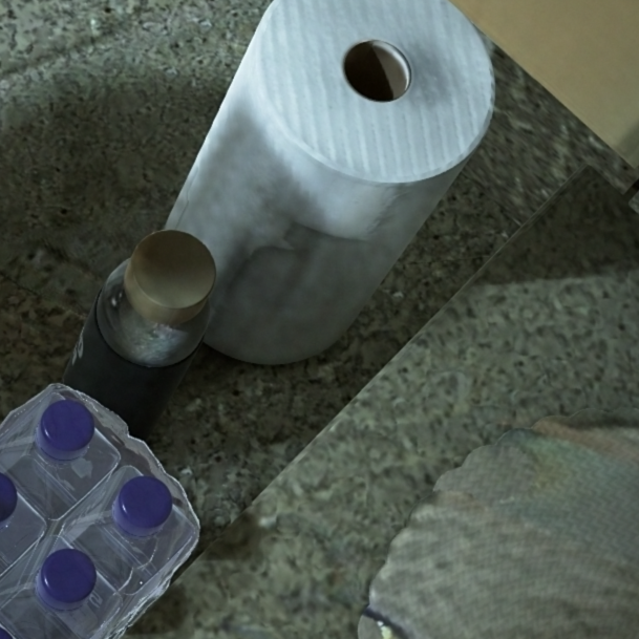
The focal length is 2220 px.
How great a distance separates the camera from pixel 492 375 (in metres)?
1.399

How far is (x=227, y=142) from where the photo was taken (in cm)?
131.2

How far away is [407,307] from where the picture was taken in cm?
153.4

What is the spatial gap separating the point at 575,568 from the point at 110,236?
0.389m

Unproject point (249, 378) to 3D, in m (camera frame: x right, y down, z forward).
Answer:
(-0.047, 0.039, 1.483)

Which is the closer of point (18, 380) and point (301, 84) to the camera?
point (301, 84)

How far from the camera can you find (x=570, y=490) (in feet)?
4.518

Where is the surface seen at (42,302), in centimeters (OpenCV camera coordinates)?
(-18.3, -1.1, 146.5)

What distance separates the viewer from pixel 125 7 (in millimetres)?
1567

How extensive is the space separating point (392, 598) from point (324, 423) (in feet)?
0.640

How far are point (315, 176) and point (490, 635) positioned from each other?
0.299 meters

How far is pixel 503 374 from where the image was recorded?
4.596 ft

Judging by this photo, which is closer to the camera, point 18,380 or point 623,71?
point 623,71

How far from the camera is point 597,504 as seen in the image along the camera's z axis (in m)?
1.378

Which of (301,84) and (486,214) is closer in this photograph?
(301,84)

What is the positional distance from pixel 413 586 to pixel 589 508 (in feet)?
0.421

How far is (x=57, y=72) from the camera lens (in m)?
1.533
